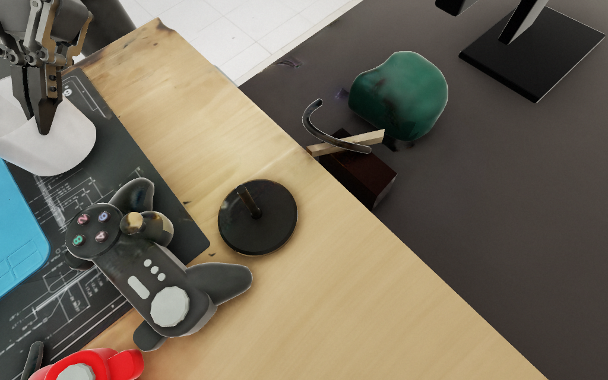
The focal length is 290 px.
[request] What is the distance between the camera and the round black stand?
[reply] 293 mm.
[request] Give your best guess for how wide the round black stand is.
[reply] 80 mm.
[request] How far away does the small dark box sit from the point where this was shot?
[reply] 355 mm.
